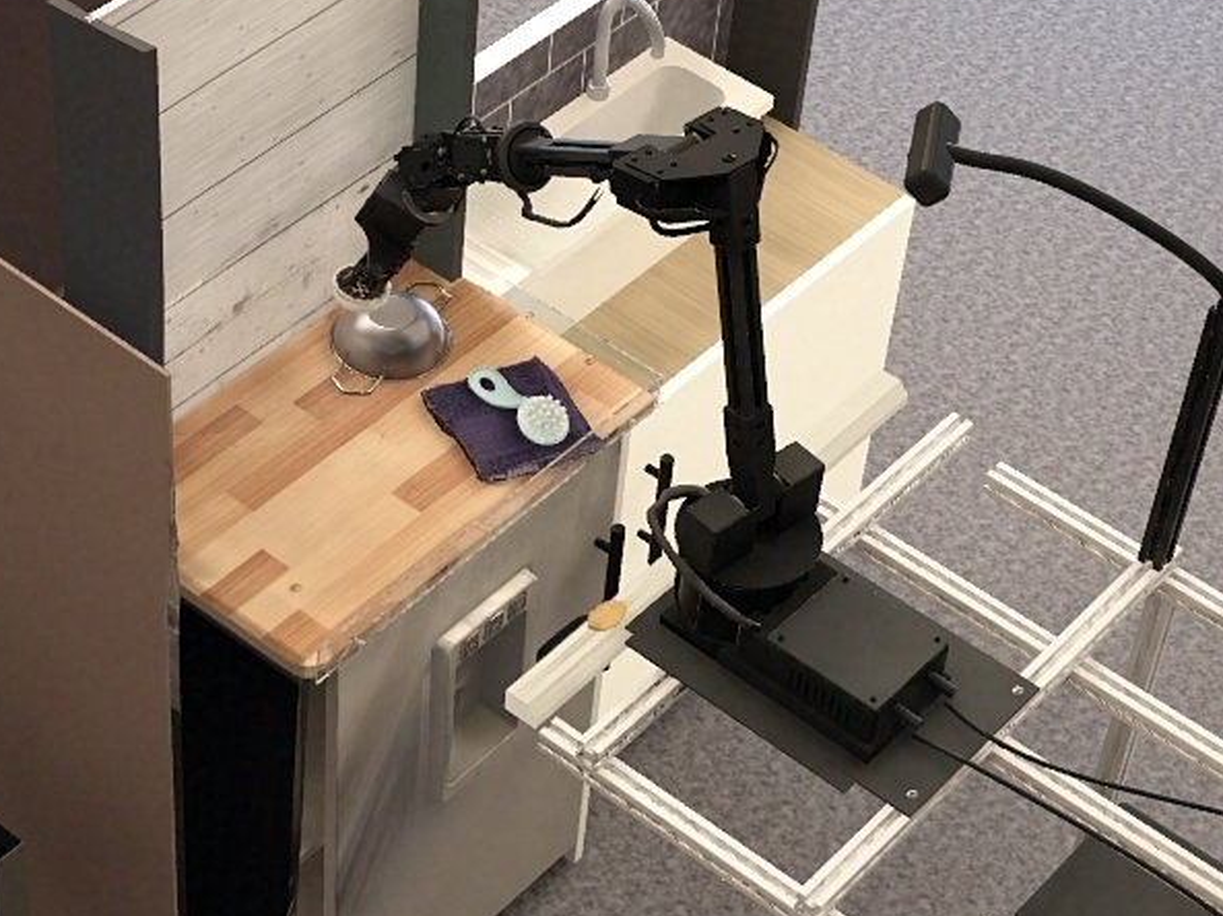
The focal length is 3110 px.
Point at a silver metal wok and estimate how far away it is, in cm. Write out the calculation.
Position in the image: (366, 345)
Opposite edges: (336, 356), (445, 320)
Size in the image = sqrt((445 - 336)^2 + (356 - 320)^2) = 115 px
Real size ≈ 9.1 cm
Depth = focal length * real size / size in the image = 3110 * 9.1 / 115 = 246.1 cm
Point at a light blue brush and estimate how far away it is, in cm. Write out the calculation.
Position in the image: (539, 423)
Opposite edges: (468, 382), (566, 431)
Size in the image = sqrt((566 - 468)^2 + (431 - 382)^2) = 110 px
Real size ≈ 8.9 cm
Depth = focal length * real size / size in the image = 3110 * 8.9 / 110 = 251.6 cm
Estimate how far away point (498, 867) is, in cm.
272.4
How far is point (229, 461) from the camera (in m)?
2.357
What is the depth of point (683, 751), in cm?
296.6
